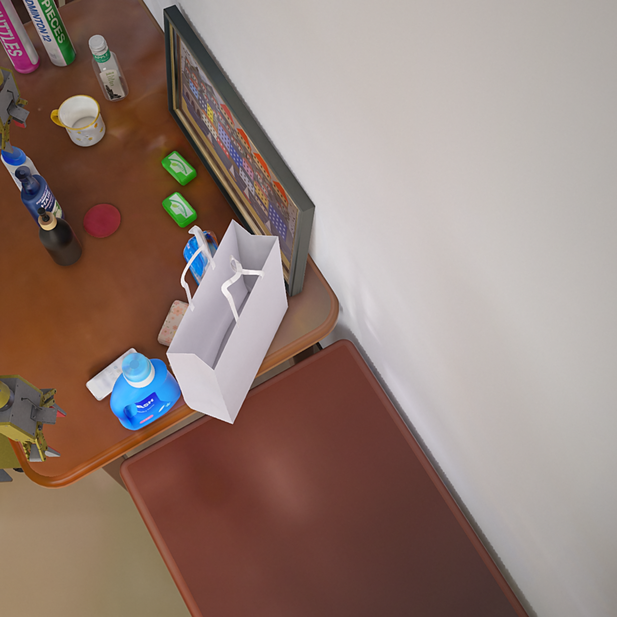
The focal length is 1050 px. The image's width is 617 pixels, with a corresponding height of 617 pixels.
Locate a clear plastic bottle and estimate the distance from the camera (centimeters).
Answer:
(117, 85), 263.7 centimeters

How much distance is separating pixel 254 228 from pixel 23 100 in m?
0.592

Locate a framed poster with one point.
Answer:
[210,106]

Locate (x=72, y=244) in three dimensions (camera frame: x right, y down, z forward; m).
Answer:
(-0.551, -0.150, 2.454)

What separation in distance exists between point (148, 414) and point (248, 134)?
2.112ft

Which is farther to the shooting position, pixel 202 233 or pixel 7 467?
pixel 7 467

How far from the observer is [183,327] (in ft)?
6.872

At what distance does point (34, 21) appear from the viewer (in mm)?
2597

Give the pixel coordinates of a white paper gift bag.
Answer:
[228, 351]

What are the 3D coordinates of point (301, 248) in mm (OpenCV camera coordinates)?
(-15, -129, 2264)

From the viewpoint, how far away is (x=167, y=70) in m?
2.536

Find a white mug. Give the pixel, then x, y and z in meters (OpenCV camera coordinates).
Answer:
[73, 111], at (-0.587, -0.493, 2.639)

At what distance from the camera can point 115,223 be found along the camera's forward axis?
8.371 feet

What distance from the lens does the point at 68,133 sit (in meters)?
2.626

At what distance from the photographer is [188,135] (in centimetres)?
261.7

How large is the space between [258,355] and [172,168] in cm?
56.0

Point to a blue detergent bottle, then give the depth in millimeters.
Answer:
(124, 402), 2201 millimeters

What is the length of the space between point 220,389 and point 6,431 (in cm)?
45.8

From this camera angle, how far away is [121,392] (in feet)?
7.201

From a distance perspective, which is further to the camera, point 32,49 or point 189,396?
point 32,49

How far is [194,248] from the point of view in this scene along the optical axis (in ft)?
7.979

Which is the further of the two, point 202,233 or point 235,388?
point 202,233
